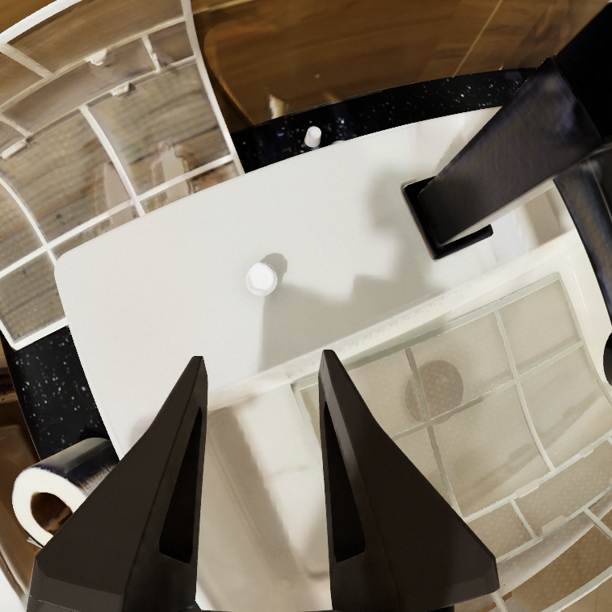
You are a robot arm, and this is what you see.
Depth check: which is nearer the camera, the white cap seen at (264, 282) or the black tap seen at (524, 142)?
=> black tap
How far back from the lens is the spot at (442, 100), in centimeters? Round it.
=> 36
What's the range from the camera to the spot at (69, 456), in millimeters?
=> 223
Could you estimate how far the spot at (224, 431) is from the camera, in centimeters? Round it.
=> 27
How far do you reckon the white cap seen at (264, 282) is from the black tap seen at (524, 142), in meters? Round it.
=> 0.12
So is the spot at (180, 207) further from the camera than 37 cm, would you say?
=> No.
